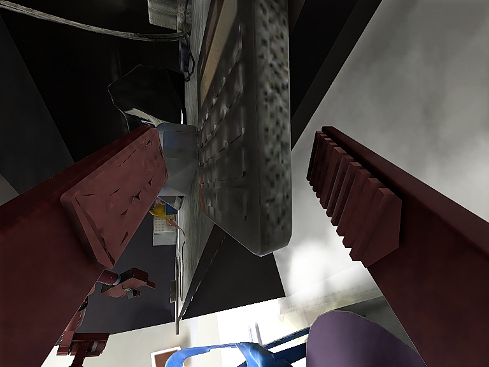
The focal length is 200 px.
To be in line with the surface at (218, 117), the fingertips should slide 1 centimeter left.
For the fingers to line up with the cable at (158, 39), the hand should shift 15 centimeters left.
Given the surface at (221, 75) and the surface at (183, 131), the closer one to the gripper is the surface at (221, 75).
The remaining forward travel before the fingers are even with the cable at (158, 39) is 37 centimeters.
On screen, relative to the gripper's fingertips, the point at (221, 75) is higher.
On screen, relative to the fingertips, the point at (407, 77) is higher.
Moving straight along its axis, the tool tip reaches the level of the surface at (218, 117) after 3 centimeters.
